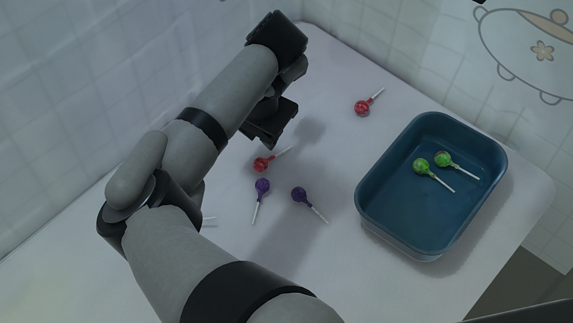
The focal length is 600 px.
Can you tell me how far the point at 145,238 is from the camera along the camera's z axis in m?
0.51

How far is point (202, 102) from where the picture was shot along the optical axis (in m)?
0.67

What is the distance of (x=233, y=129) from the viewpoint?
2.225 ft

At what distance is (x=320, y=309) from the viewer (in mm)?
374

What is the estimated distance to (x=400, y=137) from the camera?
3.235ft

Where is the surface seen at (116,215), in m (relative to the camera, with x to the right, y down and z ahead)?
(-0.161, 0.051, 0.567)

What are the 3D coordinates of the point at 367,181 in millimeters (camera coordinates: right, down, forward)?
(129, 33, 956)

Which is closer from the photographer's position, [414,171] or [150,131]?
[150,131]

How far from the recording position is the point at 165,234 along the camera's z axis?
506 millimetres

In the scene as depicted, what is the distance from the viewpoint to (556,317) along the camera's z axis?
12.20 inches

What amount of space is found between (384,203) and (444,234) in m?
0.11

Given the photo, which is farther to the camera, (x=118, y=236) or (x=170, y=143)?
(x=170, y=143)

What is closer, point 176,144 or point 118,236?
point 118,236

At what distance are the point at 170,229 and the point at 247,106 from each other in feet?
0.73

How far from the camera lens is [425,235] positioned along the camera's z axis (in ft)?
3.13

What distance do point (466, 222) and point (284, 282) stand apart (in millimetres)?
567

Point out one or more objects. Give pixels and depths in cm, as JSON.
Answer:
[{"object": "purple lollipop", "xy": [296, 195], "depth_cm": 97.9}, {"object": "red lollipop", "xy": [263, 163], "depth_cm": 101.5}, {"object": "green lollipop", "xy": [421, 166], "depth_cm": 99.7}]

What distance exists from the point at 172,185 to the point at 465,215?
22.23 inches
